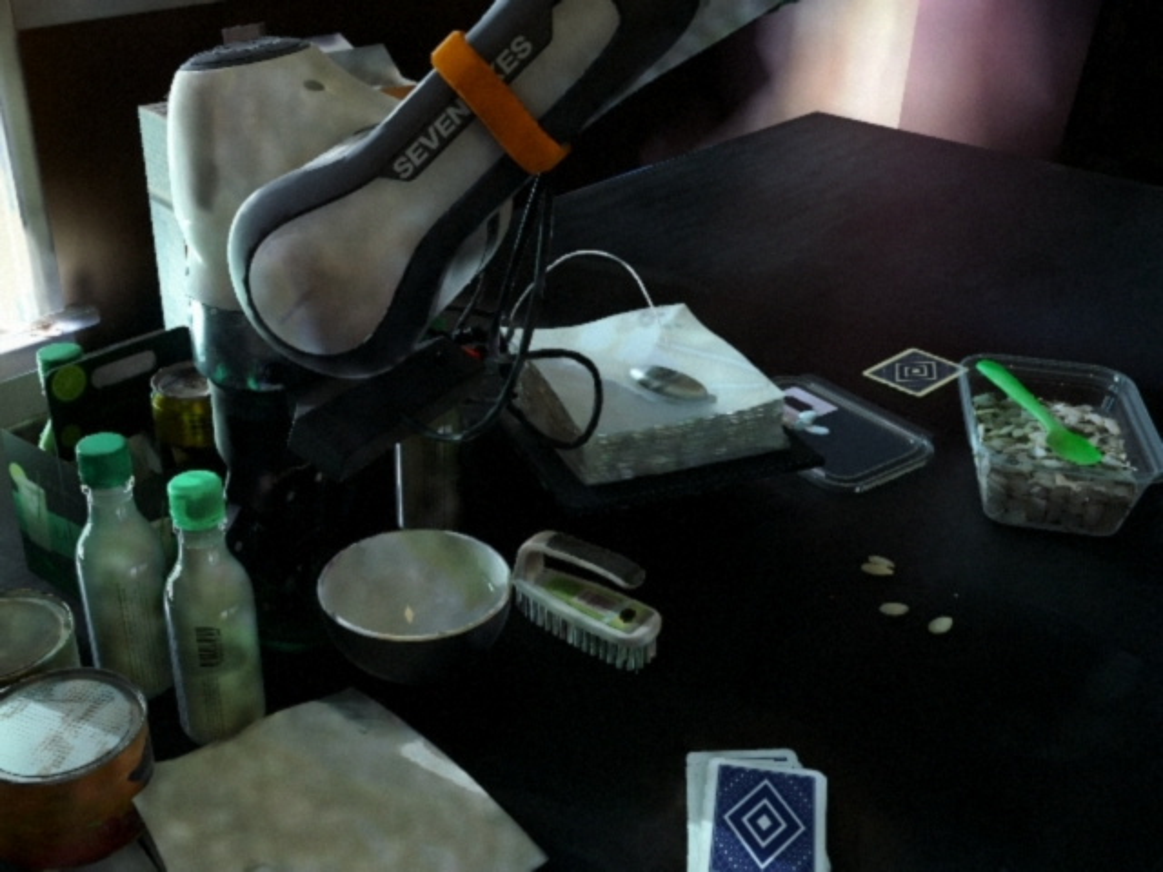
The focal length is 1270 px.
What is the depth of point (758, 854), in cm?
65.1
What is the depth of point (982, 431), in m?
1.00
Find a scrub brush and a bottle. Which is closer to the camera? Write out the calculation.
Scrub brush: at (627, 624), depth ≈ 78.8 cm
Bottle: at (213, 682), depth ≈ 69.1 cm
Comparison: 69.1 < 78.8
Answer: bottle
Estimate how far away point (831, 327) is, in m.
1.28
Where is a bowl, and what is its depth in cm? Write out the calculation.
Position in the image: (447, 609)
Edges: (319, 608), (510, 608)
Apparent span = 510 - 319 = 191 px
Actual span ≈ 11.0 cm
Depth = focal length * actual span / apparent span = 1270 * 11.0 / 191 = 73.1 cm
